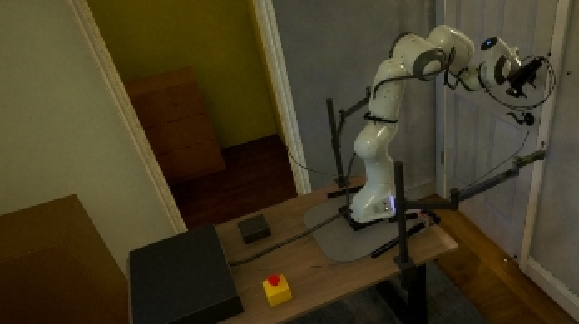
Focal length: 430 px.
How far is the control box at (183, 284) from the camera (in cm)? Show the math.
Actual size ~ 34.8 cm
Endpoints: (131, 303), (229, 269)
Size in pixels = sqrt((229 - 131)**2 + (303 - 269)**2) = 104 px
Distance from the camera = focal length * actual size / size in pixels = 430 * 34.8 / 104 = 143.9 cm
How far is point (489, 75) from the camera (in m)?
1.65
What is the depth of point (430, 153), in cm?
302.1
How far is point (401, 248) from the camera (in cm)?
155.5
